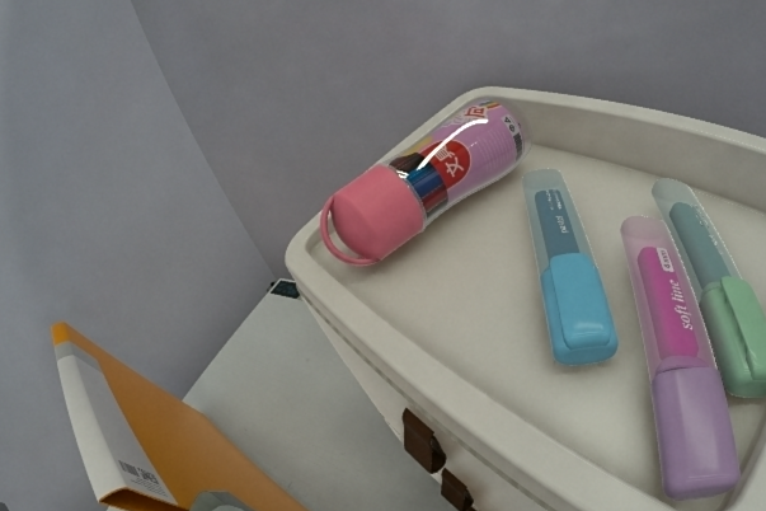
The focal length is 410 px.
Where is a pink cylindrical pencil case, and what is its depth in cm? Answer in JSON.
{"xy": [449, 151], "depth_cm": 21.0}
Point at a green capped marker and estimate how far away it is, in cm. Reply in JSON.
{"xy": [704, 262], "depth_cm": 13.8}
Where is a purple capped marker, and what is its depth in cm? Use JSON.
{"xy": [661, 262], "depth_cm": 14.6}
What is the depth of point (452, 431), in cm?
15.1
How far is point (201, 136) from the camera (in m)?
0.515
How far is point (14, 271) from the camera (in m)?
0.313
